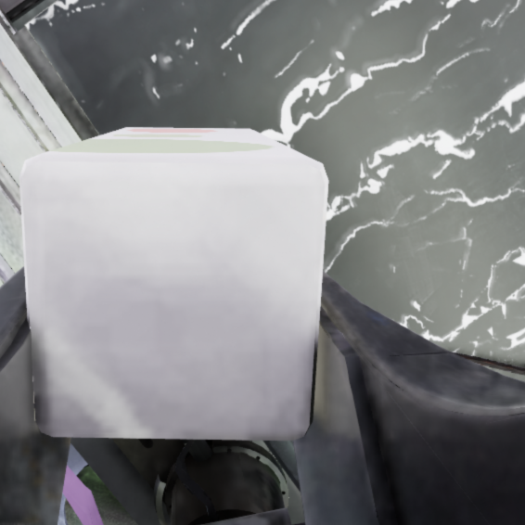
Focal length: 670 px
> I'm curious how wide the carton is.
4 cm
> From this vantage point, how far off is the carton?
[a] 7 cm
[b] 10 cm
b
